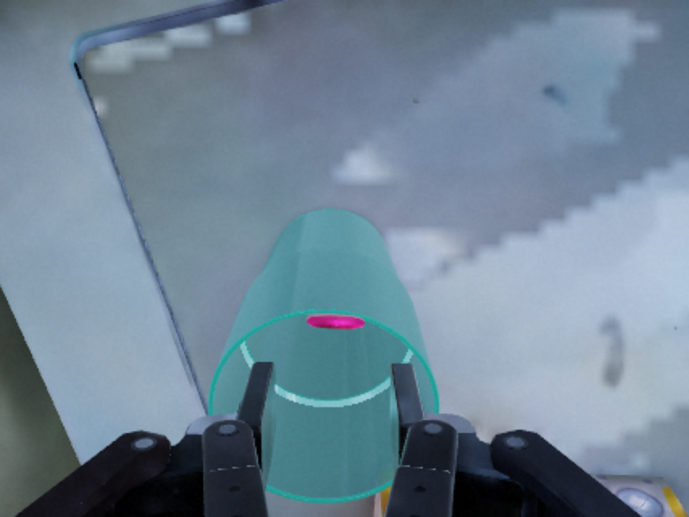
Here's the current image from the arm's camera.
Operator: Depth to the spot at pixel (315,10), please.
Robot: Approximately 34.2 cm.
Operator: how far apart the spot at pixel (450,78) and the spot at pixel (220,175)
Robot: Approximately 12.8 cm.
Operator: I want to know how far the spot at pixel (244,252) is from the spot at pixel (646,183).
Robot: Approximately 21.7 cm.
